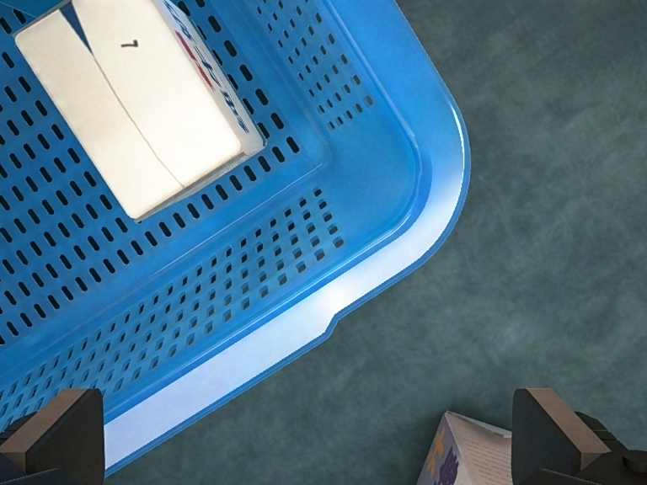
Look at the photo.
Straight-line distance, the blue basket seen at column 361, row 173 to the white milk carton seen at column 146, row 55? Answer in cm. Format: JSON
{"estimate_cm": 9.9}
Give me the direct distance from the spot at pixel column 365, row 288 to the spot at pixel column 365, row 164. Answer in cm. Format: JSON
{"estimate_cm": 6.7}
delta depth the spot at pixel column 365, row 288 vs the spot at pixel column 98, row 464? Answer in cm. Format: JSON
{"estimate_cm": 8.2}
Depth reading at the blue basket seen at column 361, row 173? Answer in cm. Format: JSON
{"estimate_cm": 29.2}
How far does the camera sit from the white milk carton seen at column 146, row 55? Answer in cm. Format: JSON
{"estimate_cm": 22.4}
Which sits in front relative to the camera, the spot at pixel column 165, row 398 or the spot at pixel column 46, row 401? Format: JSON
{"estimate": "spot at pixel column 165, row 398"}
